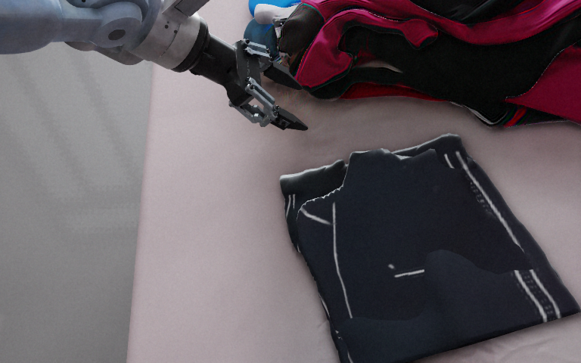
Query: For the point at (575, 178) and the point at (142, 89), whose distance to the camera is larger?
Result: the point at (142, 89)
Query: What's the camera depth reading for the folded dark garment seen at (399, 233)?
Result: 0.910 metres
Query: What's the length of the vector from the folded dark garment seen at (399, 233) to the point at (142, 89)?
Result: 1.242 metres
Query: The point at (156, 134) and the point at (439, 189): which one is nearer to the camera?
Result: the point at (439, 189)
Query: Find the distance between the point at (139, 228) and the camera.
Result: 0.991 metres
